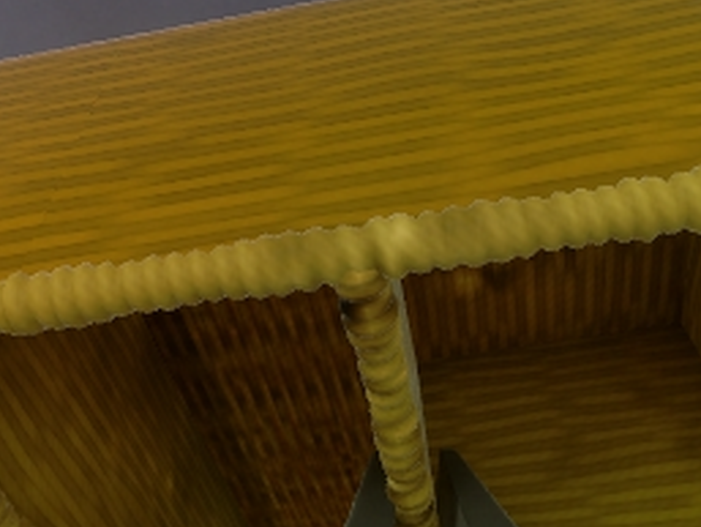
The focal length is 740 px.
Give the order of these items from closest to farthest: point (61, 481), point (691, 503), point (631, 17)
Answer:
point (631, 17)
point (61, 481)
point (691, 503)

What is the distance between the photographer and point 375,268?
86 millimetres

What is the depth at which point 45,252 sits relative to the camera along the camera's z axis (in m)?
0.10

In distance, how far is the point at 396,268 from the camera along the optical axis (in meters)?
0.09

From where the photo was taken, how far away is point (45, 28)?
14.76 inches

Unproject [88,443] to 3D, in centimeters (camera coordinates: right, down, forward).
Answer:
(-5.4, 3.7, 15.5)

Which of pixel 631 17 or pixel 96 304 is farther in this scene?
pixel 631 17

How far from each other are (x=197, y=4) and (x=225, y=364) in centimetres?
22.8

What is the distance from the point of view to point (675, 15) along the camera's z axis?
110 millimetres

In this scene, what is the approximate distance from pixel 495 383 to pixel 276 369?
6.0 centimetres

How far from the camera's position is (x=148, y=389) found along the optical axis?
0.19 metres

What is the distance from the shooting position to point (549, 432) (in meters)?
0.18

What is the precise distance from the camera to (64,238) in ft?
0.32

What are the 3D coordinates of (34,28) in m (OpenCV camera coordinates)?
(-0.162, -0.121, 0.375)

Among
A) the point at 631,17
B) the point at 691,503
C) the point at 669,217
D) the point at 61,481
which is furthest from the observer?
the point at 691,503

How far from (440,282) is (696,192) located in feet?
0.36

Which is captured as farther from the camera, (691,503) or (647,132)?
(691,503)

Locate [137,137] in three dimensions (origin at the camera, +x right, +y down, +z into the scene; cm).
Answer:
(-3.3, -1.9, 11.3)

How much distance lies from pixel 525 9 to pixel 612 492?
0.357 ft

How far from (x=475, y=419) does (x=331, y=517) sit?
0.10 metres

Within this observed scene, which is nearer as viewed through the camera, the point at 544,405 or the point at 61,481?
the point at 61,481

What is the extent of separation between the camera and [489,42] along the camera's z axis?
115mm
